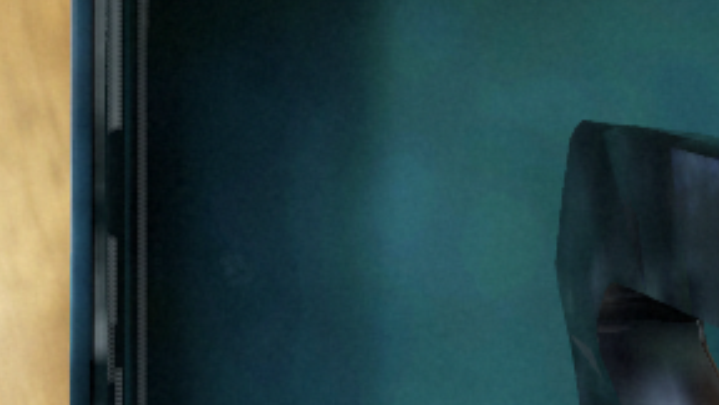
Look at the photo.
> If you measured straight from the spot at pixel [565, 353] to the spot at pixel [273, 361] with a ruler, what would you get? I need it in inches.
1.3 in.
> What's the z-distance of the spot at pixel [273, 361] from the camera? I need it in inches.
5.1 in.
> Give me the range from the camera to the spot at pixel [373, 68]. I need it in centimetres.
13.1 cm.
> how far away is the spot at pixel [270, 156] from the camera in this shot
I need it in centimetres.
12.8 cm.
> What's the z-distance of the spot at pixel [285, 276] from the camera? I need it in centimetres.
12.9 cm.
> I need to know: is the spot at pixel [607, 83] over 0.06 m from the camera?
Yes.
